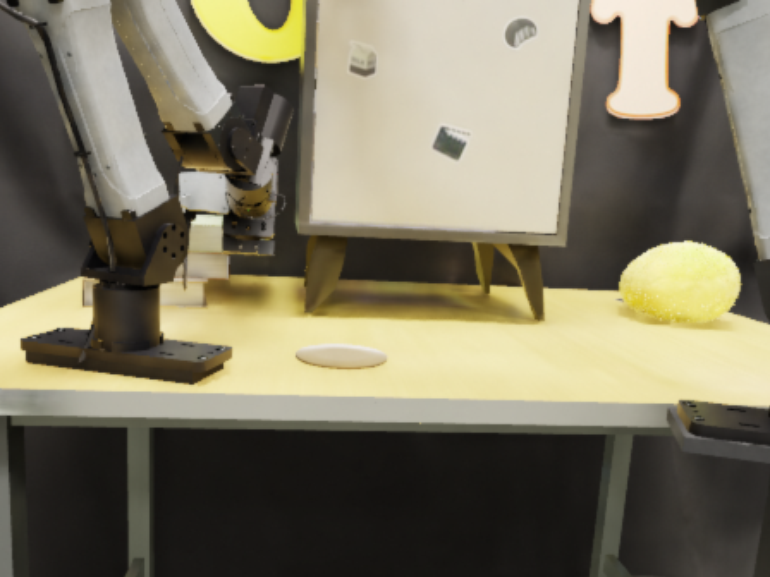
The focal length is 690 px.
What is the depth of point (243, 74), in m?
1.344
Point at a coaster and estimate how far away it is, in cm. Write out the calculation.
Location: (315, 356)
Opposite edges: (296, 356), (386, 356)
Span in pixels = 386 - 296 = 90 px
Physical span ≈ 10.1 cm
Depth = focal length · physical span / span in pixels = 690 · 10.1 / 90 = 77.4 cm
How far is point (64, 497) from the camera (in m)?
1.413
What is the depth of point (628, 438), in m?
1.439
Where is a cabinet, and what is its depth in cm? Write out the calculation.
Location: (375, 146)
Opposite edges: (297, 152), (573, 160)
Span in pixels = √((573 - 297)² + (160 - 152)²) = 276 px
Physical span ≈ 39.7 cm
Depth = focal length · physical span / span in pixels = 690 · 39.7 / 276 = 99.3 cm
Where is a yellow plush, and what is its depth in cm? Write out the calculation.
Location: (693, 282)
Opposite edges: (679, 242), (679, 322)
Span in pixels = 322 - 242 = 80 px
Physical span ≈ 12.9 cm
Depth = focal length · physical span / span in pixels = 690 · 12.9 / 80 = 111.3 cm
